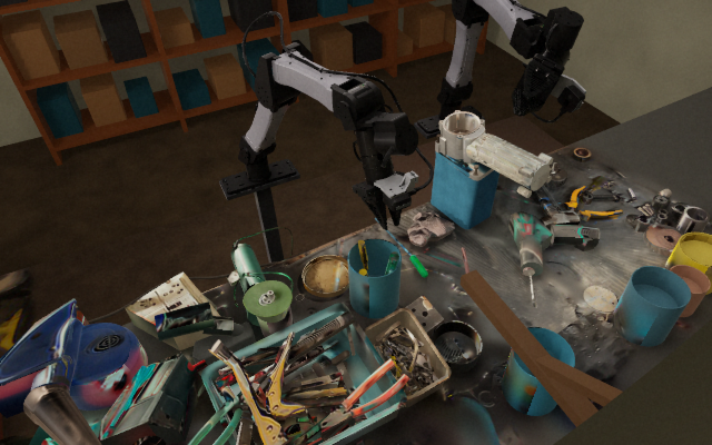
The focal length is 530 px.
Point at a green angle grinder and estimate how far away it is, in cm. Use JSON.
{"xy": [260, 298], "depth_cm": 104.0}
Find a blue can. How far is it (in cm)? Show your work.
Location: (660, 290)
Opposite edges: (633, 342), (669, 270)
Apparent span = √((669 - 633)² + (342 - 270)²) = 80 px
Physical span ≈ 15.8 cm
Depth = focal length · physical span / apparent span = 530 · 15.8 / 80 = 104.7 cm
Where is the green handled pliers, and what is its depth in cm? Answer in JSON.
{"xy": [238, 402], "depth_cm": 90.0}
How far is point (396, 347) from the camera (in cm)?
101.6
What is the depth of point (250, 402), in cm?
86.6
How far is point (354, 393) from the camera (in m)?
0.919
